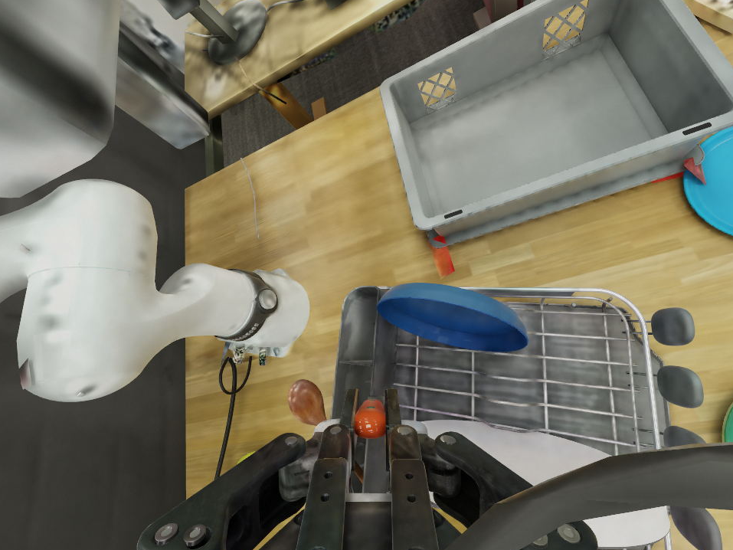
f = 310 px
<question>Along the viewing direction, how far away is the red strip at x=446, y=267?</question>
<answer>541 millimeters</answer>
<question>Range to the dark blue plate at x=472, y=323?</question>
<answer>411 millimeters</answer>
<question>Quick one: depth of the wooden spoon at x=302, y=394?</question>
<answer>378 millimeters</answer>
